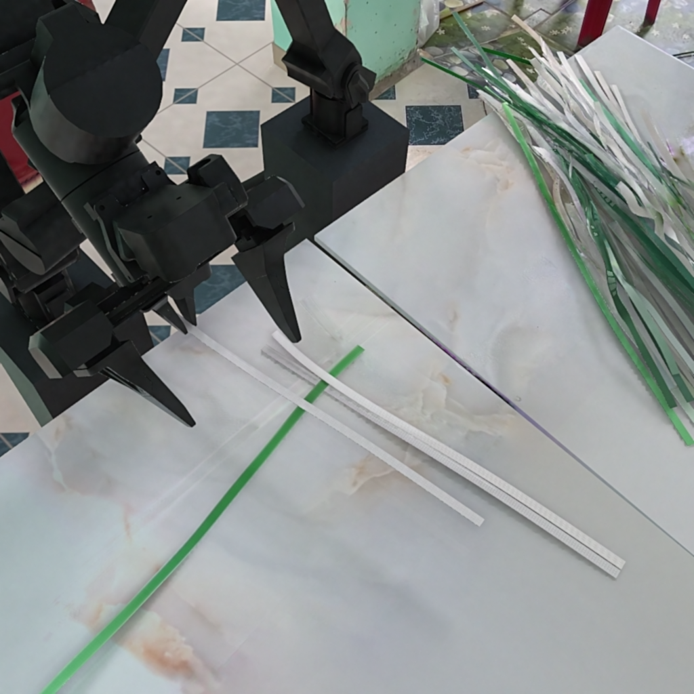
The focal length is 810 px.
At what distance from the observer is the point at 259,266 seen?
528 mm

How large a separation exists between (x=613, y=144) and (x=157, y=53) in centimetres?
59.6

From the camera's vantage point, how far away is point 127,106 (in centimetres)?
40.0

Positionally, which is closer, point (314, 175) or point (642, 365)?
point (642, 365)

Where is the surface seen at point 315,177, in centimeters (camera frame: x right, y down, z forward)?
(-4.0, -21.8, 104.0)

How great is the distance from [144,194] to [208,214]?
0.204 feet

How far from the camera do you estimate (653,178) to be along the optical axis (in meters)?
0.989

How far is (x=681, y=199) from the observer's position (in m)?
0.998

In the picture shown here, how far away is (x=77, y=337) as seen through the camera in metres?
0.452

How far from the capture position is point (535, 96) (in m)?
1.100

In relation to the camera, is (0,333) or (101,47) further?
(0,333)

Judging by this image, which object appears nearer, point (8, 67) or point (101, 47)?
point (101, 47)

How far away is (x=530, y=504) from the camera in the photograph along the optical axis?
30.80 inches

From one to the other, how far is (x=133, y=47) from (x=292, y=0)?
46.4 centimetres

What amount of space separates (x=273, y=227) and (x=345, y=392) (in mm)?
360

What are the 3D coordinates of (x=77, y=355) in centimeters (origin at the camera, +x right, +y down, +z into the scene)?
(-15.0, 0.5, 45.2)

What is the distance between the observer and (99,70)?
0.394m
